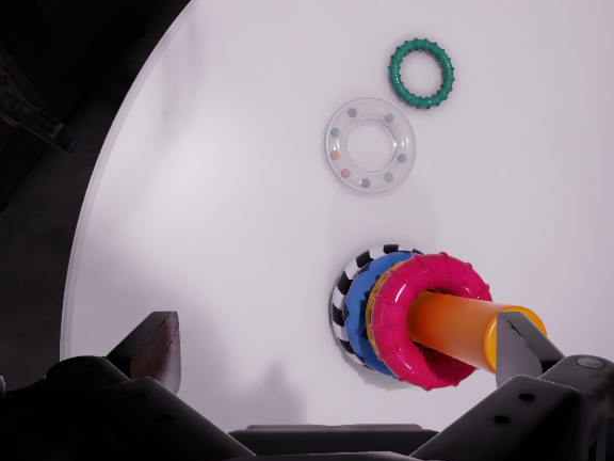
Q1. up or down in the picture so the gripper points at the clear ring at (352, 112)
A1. up

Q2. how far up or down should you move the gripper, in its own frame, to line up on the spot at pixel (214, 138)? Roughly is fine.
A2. up by 5 centimetres

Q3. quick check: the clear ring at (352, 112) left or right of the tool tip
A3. right

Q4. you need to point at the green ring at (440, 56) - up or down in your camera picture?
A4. up

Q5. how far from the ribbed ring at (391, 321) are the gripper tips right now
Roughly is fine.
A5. ~23 centimetres

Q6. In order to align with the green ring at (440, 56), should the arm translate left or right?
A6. right

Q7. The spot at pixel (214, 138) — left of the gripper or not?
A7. yes

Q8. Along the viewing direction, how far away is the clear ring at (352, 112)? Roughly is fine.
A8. ~49 centimetres

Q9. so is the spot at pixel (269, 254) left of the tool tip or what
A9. yes

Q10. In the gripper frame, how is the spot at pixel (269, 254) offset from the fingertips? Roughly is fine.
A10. left by 6 centimetres, down by 4 centimetres, forward by 30 centimetres

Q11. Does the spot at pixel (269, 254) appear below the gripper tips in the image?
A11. no

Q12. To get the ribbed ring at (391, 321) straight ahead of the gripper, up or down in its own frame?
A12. down

